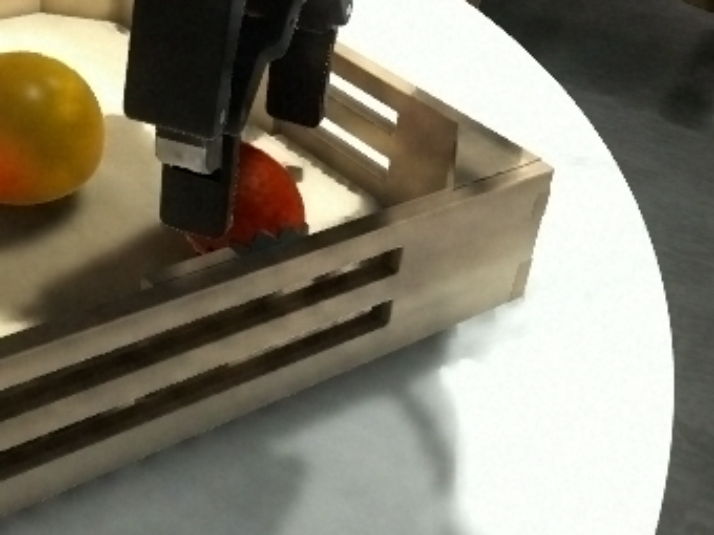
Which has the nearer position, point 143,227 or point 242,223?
point 242,223

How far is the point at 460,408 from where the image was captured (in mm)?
383

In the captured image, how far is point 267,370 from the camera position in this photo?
0.363 m

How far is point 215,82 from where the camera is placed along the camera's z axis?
30.9cm

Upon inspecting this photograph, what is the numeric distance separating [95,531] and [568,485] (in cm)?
13.8

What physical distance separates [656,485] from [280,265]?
130 mm

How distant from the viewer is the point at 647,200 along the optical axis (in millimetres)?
2124

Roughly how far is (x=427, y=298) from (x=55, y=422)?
0.138 metres

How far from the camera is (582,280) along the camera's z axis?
45.6 cm

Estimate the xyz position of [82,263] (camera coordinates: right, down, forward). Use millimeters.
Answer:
(-95, -1, 409)

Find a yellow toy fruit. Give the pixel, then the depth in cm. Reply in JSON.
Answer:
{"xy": [22, 137], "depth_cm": 40.5}

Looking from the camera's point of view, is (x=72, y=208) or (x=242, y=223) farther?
(x=72, y=208)

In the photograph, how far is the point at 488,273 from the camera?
41.7 cm

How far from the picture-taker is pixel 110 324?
12.05 inches

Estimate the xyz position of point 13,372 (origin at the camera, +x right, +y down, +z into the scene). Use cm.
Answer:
(-8.5, 2.6, 29.2)

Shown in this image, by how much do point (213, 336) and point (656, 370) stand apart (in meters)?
0.161

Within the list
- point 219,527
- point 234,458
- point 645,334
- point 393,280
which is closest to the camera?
point 219,527

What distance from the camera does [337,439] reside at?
1.187ft
